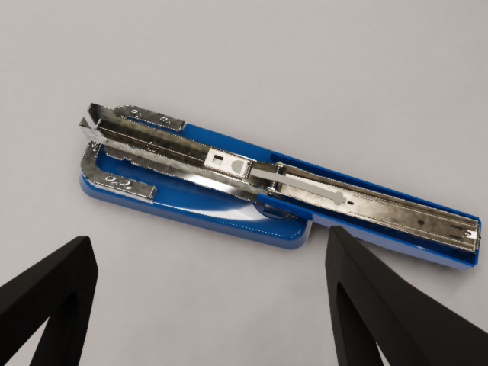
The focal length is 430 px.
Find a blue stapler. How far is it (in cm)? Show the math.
Pixel: (259, 200)
Opposite edges: (87, 144), (478, 256)
Span in pixels = √((478 - 87)² + (256 - 144)²) = 407 px
Real span ≈ 21.3 cm
Depth = focal length · real span / span in pixels = 430 · 21.3 / 407 = 22.5 cm
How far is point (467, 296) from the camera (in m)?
0.227
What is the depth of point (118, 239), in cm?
23.8
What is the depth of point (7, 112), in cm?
27.1
